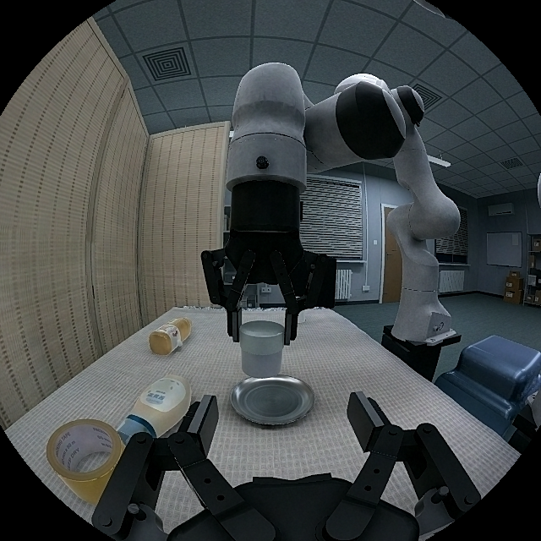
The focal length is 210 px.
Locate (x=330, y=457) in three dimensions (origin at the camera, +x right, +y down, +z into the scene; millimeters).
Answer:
(73, 227, 182)

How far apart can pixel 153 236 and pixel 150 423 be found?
0.978m

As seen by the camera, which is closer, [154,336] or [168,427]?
[168,427]

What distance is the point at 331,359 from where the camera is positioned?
45.3 centimetres

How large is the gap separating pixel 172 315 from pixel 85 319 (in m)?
0.347

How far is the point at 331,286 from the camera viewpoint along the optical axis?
1.772 meters

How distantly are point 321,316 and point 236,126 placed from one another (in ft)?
2.414

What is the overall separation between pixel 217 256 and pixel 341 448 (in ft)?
0.933

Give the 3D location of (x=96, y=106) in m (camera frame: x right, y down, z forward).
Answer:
(-0.534, -0.505, 0.361)

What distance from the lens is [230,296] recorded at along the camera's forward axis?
8.83 inches

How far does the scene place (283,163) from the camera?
18.1 cm

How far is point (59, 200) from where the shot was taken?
33.2 cm

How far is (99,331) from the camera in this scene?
1.716 feet

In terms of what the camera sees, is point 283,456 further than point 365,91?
Yes

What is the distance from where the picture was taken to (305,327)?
2.242ft

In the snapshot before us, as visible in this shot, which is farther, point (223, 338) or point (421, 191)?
point (223, 338)

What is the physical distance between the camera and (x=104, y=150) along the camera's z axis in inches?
18.83
